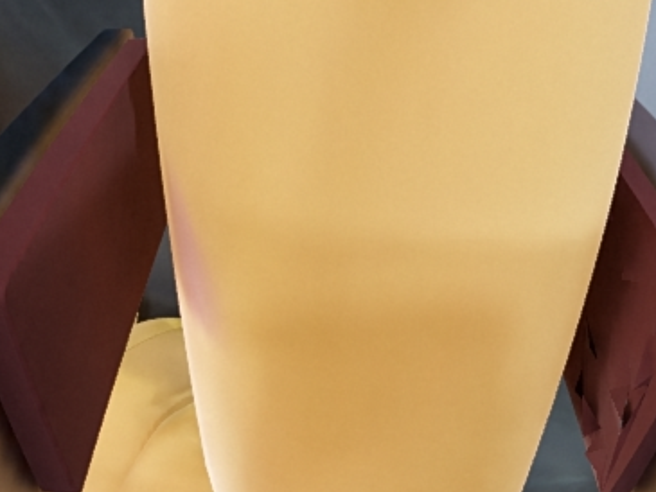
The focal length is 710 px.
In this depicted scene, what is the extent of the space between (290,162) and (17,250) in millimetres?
18

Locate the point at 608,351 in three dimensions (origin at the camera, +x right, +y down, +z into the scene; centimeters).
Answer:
(2.1, 0.8, 5.0)

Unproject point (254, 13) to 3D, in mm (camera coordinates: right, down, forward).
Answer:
(-4, -14, 40)

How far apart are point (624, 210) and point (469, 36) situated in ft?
0.066

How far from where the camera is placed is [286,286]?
0.050 meters

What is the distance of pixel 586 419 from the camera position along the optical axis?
5.3 centimetres

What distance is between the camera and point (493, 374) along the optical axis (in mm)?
49

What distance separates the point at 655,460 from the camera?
0.046 metres

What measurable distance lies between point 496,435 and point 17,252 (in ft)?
0.123

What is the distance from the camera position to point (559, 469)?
246mm

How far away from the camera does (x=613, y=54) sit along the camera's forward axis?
0.118 feet

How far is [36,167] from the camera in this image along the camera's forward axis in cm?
4.9

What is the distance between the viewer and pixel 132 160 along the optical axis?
0.065m
